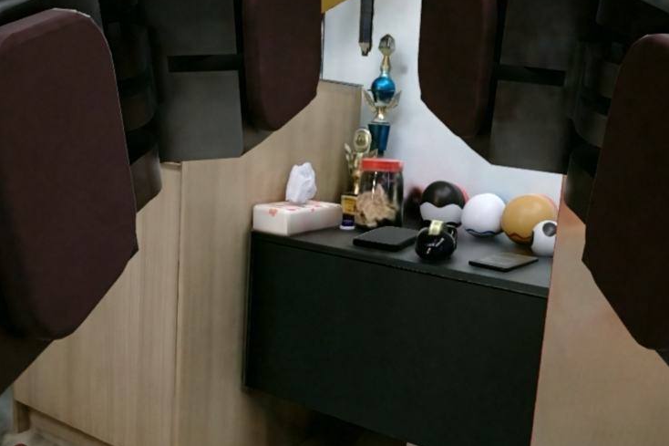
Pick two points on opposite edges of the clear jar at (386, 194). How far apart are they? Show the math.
Actual span ≈ 10.6 cm
Edge pixels: (357, 193), (403, 195)
Apparent span = sqrt((403 - 357)^2 + (195 - 193)^2) = 46 px
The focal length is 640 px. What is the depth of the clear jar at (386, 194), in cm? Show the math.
Distance = focal length * actual span / apparent span = 640 * 10.6 / 46 = 147.5 cm
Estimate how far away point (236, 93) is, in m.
0.104
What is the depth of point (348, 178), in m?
1.663
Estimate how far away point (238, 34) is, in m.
0.101
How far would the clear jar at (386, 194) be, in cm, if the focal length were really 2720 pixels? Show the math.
Distance = focal length * actual span / apparent span = 2720 * 10.6 / 46 = 626.8 cm
